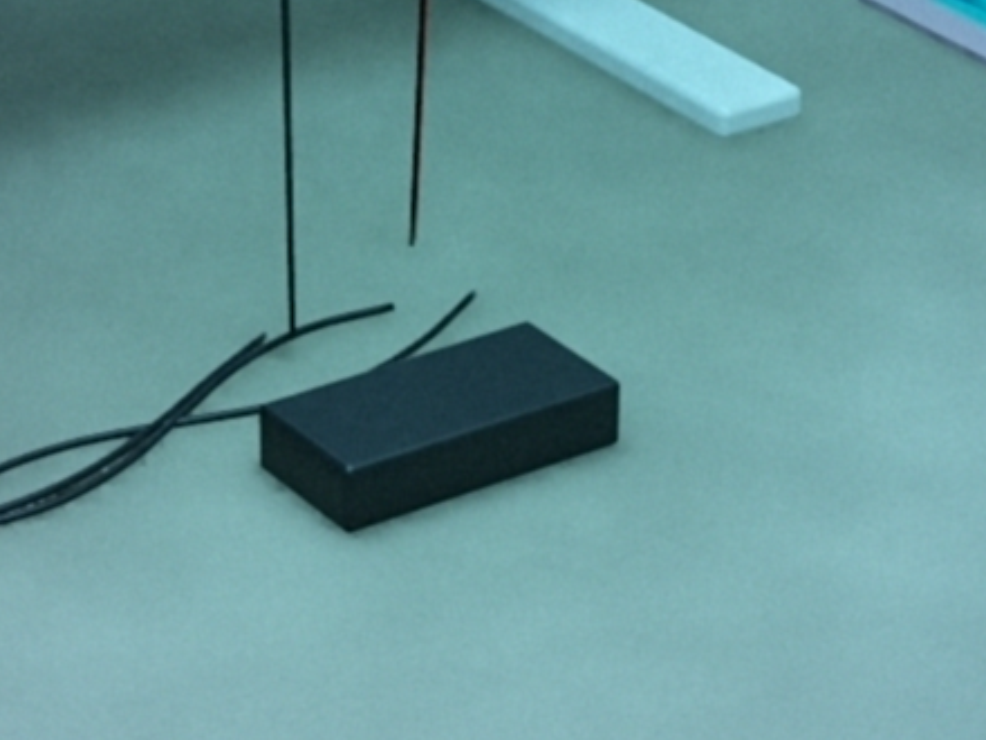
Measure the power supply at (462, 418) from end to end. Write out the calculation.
Physical span ≈ 23.2 cm
Endpoints: (275, 478), (606, 373)
Span in pixels = √((606 - 275)² + (478 - 373)²) = 347 px
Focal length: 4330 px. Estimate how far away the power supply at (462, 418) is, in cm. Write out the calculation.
Distance from the camera = focal length · physical span / span in pixels = 4330 · 23.2 / 347 = 289.5 cm
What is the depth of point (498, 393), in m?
2.853
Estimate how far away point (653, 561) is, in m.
2.755
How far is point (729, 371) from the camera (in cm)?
298.7
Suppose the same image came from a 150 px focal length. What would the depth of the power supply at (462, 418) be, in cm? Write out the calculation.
Distance from the camera = focal length · physical span / span in pixels = 150 · 23.2 / 347 = 10.0 cm
